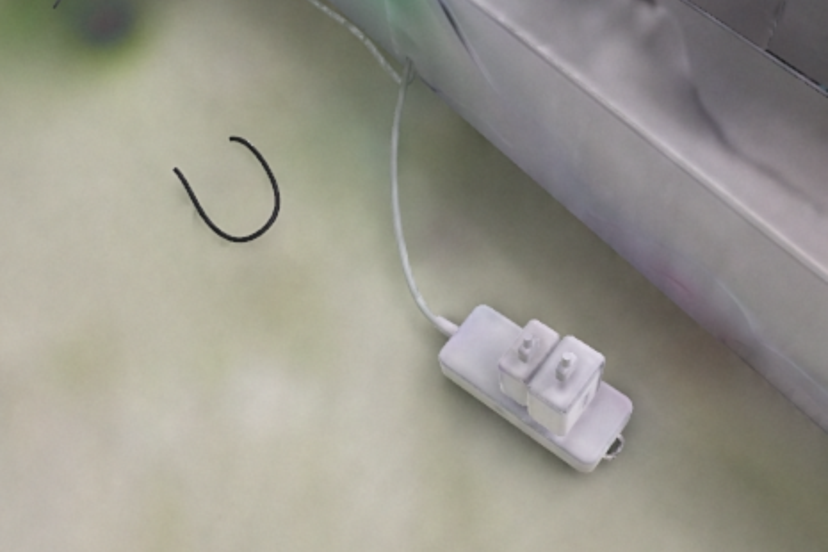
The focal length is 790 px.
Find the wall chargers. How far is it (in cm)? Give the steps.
Pixel: (527, 376)
Edges: (509, 345), (589, 402)
Apparent size = √((589 − 509)² + (402 − 345)²) = 98 px
Physical size ≈ 5.7 cm
Distance = focal length × physical size ÷ apparent size = 790 × 5.7 ÷ 98 = 45.9 cm
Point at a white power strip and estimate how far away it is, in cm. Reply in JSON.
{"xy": [600, 421], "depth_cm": 47.4}
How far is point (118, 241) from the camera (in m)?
0.632
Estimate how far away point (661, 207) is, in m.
0.460
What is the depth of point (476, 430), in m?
0.516
